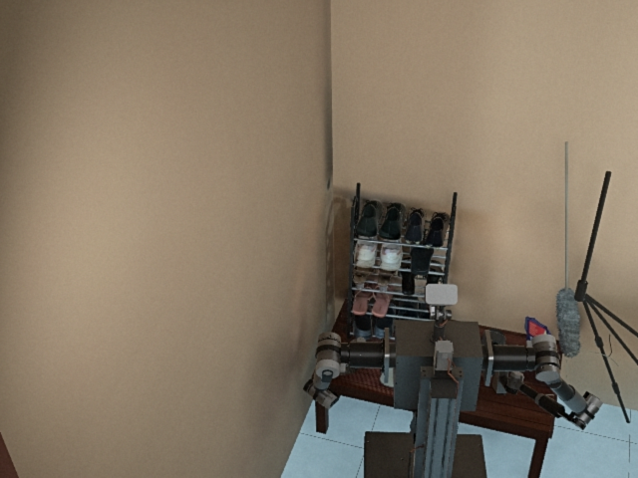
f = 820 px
Q: In this picture, how far from the camera is the metal shoe rack located at x=355, y=219? Round it.
A: 3.7 m
Q: Now find how far the white sneaker located at x=393, y=260 is from the dark shoe located at x=412, y=224. Round it.
A: 0.2 m
Q: If I'm looking through this camera, how far away is the dark shoe located at x=412, y=224? Round it.
A: 3.6 m
Q: distance camera the surface at x=416, y=265
Round it.
A: 3.6 m
Q: How far away from the viewer does the surface at x=352, y=343 sit? Round it.
A: 3.0 m
Q: Compare the surface at x=520, y=368 with the surface at x=475, y=448: which one is closer to the camera?
A: the surface at x=520, y=368
Q: Quick one: depth of the surface at x=319, y=379? Round it.
A: 3.2 m
